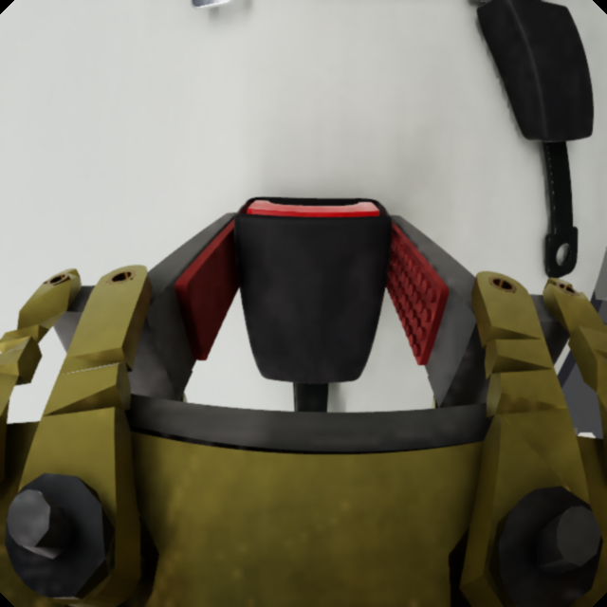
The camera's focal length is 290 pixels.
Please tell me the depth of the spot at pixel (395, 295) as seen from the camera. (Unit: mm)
87 mm

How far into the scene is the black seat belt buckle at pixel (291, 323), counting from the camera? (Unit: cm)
9.8 cm

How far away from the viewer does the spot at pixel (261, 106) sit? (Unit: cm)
10.7 cm

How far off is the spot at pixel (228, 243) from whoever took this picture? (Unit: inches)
3.3 in

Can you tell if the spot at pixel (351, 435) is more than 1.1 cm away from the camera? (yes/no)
yes

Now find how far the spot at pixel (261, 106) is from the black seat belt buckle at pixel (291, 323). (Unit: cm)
9.6 cm

